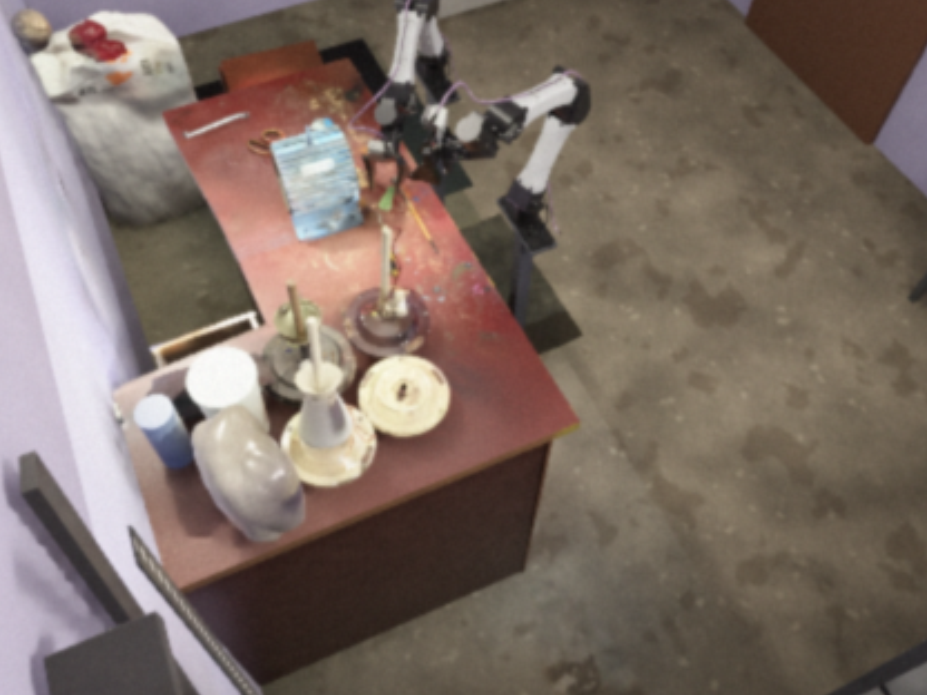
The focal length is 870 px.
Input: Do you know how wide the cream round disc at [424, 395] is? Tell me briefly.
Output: The cream round disc at [424, 395]: about 0.21 m.
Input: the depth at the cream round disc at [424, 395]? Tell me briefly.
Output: 1.96 m.
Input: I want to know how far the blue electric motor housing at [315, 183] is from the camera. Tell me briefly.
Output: 2.20 m or so.
